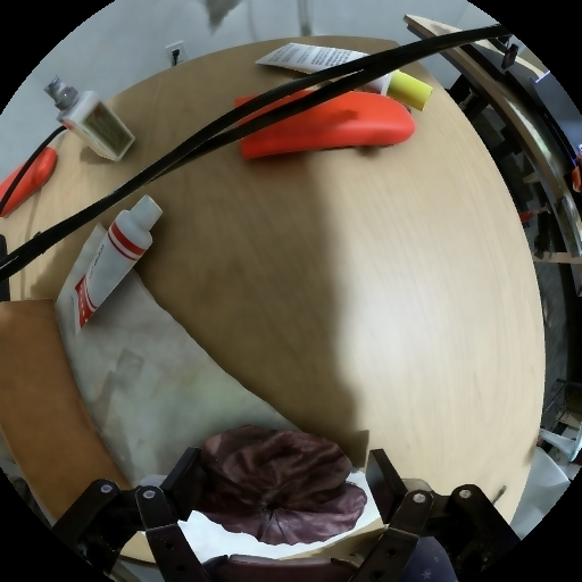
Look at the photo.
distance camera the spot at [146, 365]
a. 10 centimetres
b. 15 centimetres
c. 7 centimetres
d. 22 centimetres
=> a
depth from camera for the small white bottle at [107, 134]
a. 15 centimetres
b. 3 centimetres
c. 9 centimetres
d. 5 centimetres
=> c
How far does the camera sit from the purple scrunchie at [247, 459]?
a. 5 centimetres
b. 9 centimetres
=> b
